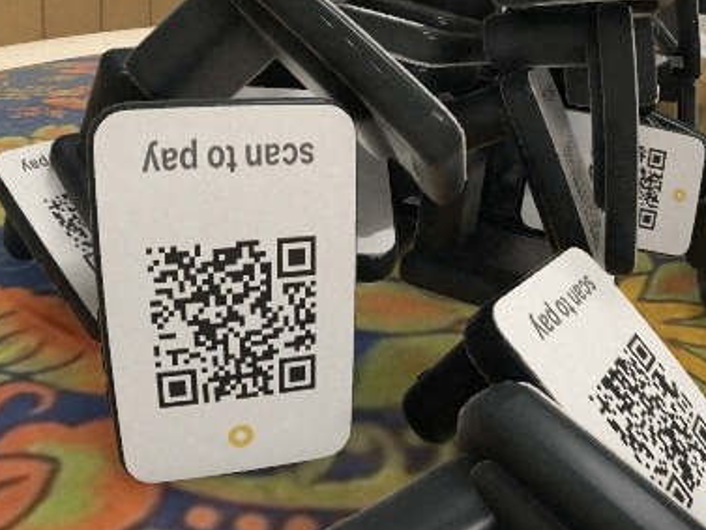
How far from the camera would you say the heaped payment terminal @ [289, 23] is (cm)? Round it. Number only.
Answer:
23
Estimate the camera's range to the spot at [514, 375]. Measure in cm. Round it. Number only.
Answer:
20
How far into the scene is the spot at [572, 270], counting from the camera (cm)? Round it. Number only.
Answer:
26
